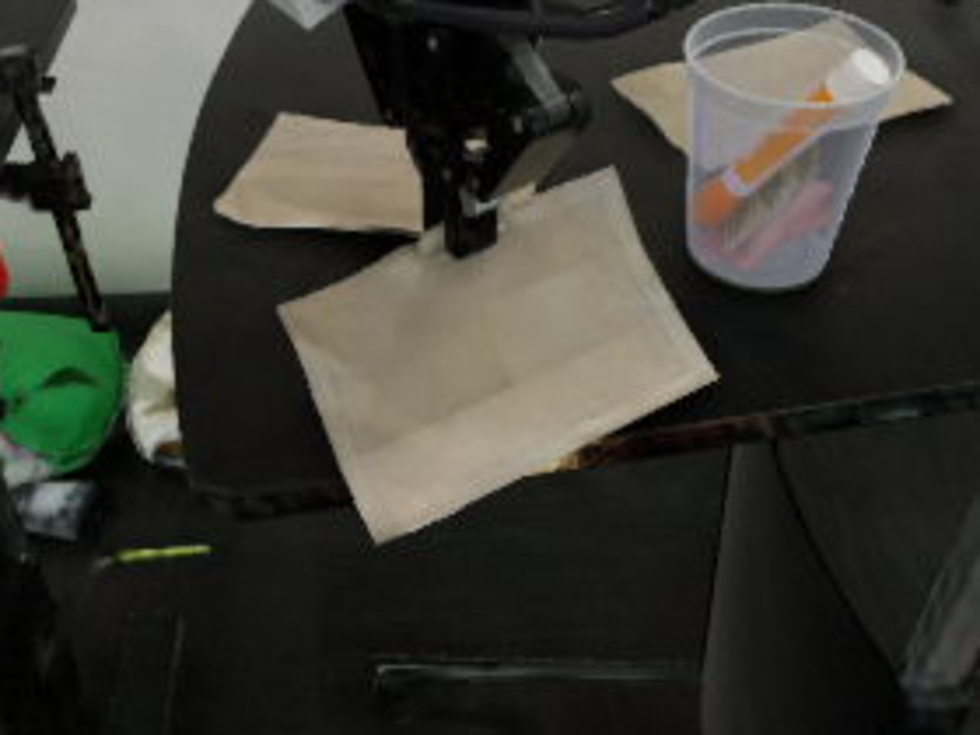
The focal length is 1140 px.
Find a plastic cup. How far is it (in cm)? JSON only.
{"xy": [785, 222], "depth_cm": 51.4}
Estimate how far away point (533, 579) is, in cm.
157.5
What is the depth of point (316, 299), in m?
0.461
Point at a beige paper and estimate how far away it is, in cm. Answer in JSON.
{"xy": [320, 159], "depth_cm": 65.4}
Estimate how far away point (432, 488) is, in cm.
46.2
